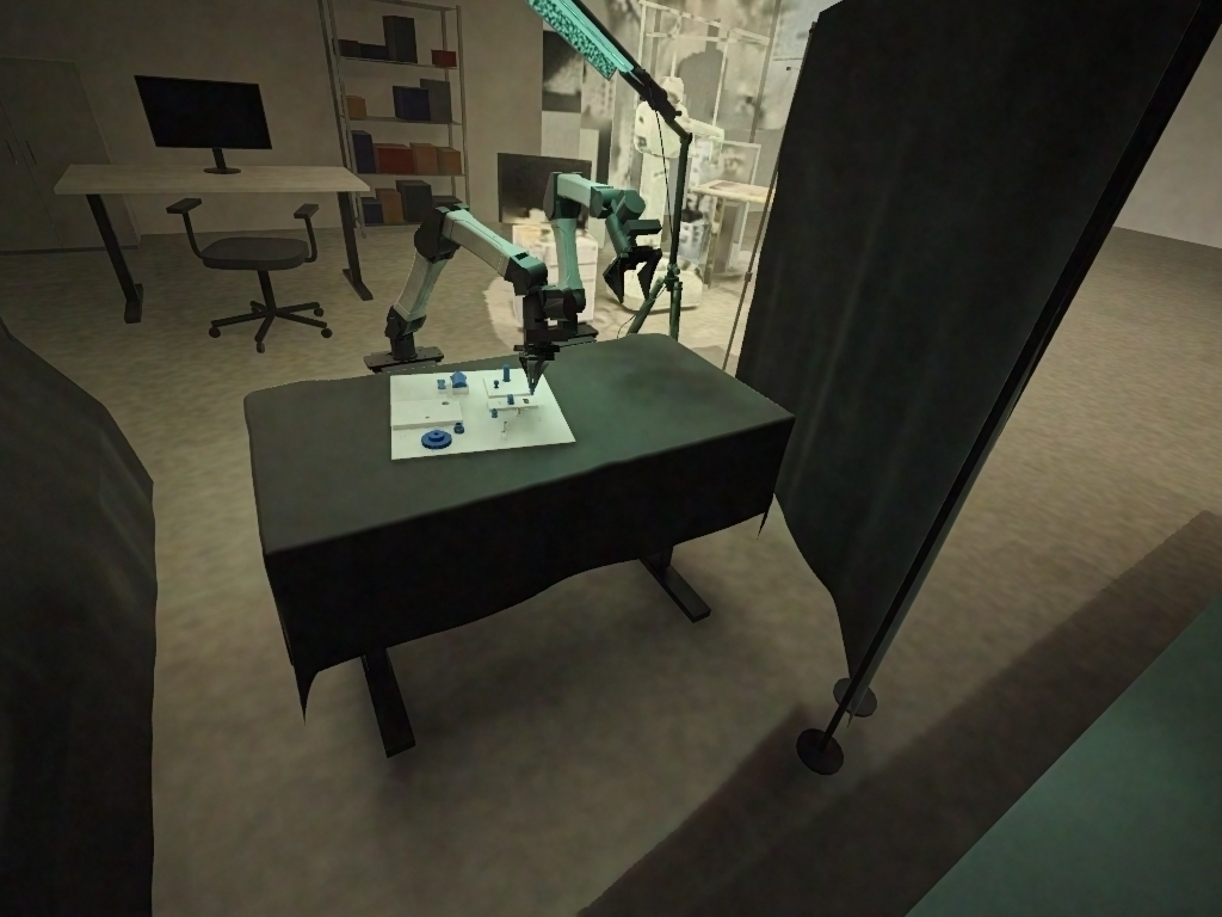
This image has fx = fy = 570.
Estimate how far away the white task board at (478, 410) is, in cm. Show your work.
Actual size ≈ 38.1 cm
Edge pixels: (391, 419), (557, 403)
Apparent size = sqrt((557 - 391)^2 + (419 - 403)^2) = 167 px
Distance from the camera = focal length * actual size / apparent size = 570 * 38.1 / 167 = 130.0 cm
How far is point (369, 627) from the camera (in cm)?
109.6
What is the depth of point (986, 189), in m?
1.227
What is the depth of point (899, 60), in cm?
167.1
